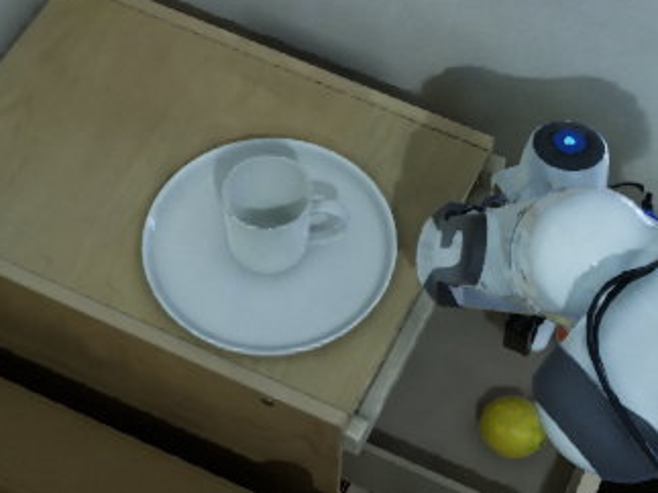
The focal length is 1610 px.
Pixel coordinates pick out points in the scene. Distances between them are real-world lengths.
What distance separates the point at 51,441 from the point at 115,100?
1.302ft

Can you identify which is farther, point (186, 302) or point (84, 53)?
point (84, 53)

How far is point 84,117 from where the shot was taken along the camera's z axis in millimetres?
1789

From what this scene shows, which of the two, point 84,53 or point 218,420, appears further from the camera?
point 84,53

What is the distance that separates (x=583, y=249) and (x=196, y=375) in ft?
2.04

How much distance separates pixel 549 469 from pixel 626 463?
0.71 m

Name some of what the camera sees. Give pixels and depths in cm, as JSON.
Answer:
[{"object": "white mug", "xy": [267, 245], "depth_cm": 161.1}, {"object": "lemon", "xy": [520, 430], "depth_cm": 172.2}]

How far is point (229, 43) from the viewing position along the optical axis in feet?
6.05

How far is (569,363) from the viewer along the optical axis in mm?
1083

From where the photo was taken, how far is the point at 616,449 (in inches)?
41.82

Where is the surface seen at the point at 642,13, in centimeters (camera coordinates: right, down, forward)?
(32.9, -24.4, 166.0)

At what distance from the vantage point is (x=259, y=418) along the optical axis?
166.5 cm

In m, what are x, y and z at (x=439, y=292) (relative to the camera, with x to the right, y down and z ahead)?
(0.100, 0.042, 1.470)

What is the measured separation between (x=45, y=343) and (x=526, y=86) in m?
0.61

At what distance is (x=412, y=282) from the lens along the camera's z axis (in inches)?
66.35

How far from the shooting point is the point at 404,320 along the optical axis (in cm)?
170.2

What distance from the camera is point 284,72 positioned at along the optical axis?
1.83 metres
